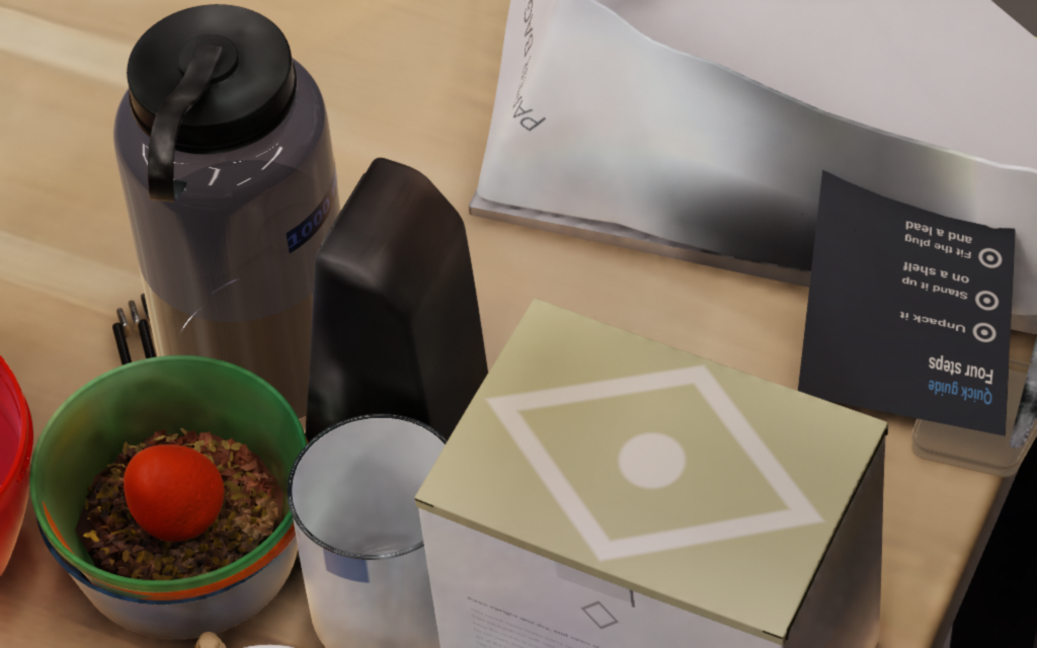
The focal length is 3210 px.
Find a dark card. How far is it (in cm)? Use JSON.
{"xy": [896, 266], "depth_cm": 144.0}
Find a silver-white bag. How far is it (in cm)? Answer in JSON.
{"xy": [588, 92], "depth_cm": 149.2}
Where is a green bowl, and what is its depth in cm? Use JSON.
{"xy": [207, 588], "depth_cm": 135.3}
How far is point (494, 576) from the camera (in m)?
1.274
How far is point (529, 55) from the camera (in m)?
1.525
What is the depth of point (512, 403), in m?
1.280
